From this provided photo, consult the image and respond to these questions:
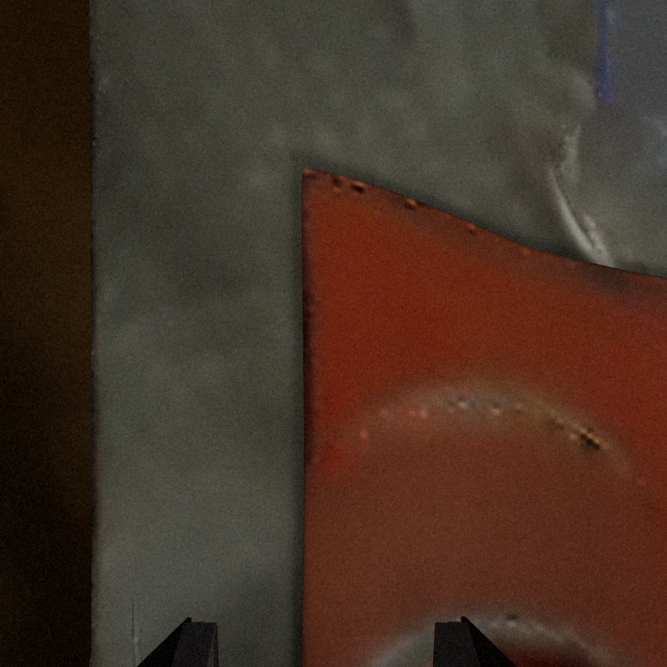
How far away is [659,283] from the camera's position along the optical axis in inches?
7.03

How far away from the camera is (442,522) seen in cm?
17.6

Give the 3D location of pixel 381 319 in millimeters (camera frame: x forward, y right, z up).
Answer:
(178, 12, 3)

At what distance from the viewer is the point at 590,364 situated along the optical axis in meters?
0.178

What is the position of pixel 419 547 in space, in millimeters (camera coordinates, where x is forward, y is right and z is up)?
(176, 21, -51)

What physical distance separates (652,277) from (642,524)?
60mm

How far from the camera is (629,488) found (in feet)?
0.578

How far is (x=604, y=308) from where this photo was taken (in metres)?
0.178

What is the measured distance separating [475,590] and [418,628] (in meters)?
0.016

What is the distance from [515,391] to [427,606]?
5.6cm

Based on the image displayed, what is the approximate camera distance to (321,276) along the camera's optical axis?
0.178 m

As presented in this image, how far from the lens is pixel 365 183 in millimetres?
179

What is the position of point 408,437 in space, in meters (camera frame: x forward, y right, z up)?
(0.177, 0.018, -0.025)

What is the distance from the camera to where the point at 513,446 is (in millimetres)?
177

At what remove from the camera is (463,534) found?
0.576 feet

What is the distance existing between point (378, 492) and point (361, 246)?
0.060 meters

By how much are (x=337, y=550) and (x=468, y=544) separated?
0.031 meters

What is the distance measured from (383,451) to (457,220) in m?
0.060
